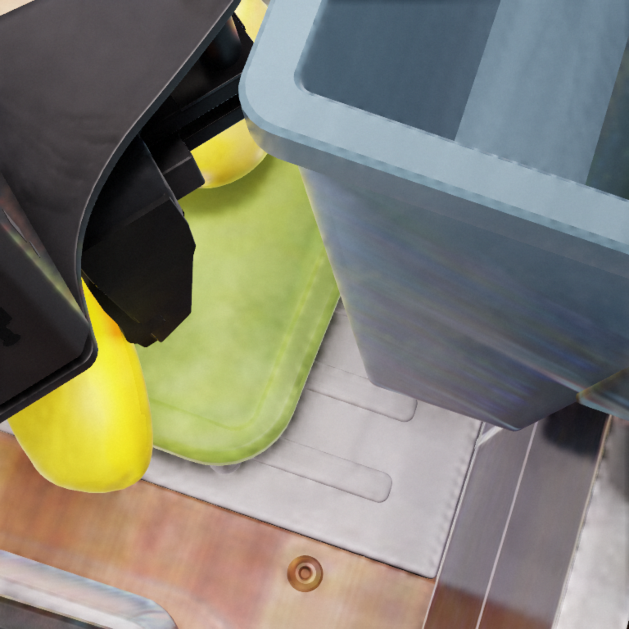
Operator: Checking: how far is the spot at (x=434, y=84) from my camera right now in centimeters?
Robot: 19.0 centimetres
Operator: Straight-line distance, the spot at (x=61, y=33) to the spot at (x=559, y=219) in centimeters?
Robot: 7.1 centimetres
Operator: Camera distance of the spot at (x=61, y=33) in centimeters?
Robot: 15.0 centimetres
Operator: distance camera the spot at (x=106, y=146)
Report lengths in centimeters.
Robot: 14.4 centimetres
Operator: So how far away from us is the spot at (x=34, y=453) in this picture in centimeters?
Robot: 18.9 centimetres
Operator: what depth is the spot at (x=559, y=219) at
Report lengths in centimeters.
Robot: 10.6 centimetres
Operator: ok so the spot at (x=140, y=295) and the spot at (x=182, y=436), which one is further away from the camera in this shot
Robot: The spot at (x=182, y=436)
